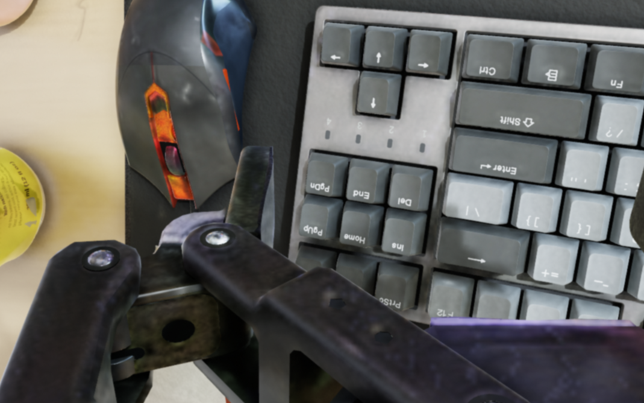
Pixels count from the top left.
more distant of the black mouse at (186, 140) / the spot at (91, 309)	the black mouse at (186, 140)
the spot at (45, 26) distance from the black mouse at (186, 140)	0.126 meters
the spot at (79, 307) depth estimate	0.100 meters
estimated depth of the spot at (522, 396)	0.089 meters
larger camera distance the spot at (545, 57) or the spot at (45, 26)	the spot at (45, 26)
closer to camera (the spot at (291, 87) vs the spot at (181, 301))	the spot at (181, 301)
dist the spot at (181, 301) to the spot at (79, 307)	0.018 meters
